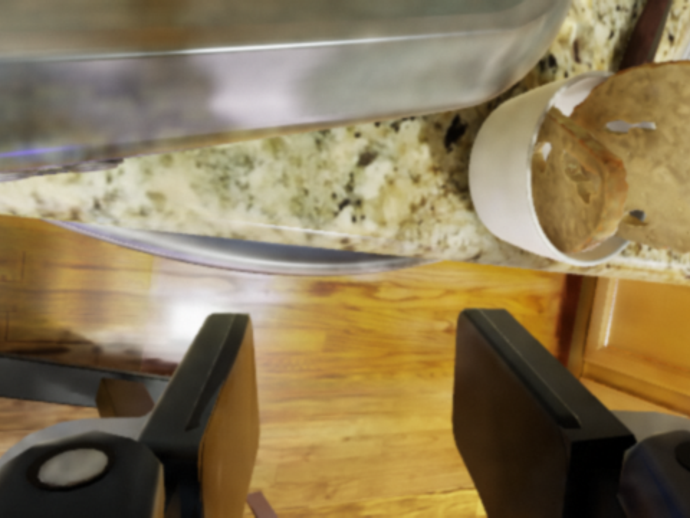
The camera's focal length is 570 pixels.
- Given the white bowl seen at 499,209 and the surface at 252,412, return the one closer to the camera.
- Pretty sure it's the surface at 252,412.
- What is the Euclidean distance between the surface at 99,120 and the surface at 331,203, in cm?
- I'd say 23.5 cm.
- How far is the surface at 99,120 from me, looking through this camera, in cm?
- Looks like 7.6 cm.
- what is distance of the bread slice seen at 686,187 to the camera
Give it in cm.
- It's 30.2 cm away.
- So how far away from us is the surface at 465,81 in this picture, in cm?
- It's roughly 10.5 cm from the lens.
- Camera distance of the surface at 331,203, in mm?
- Around 308 mm.
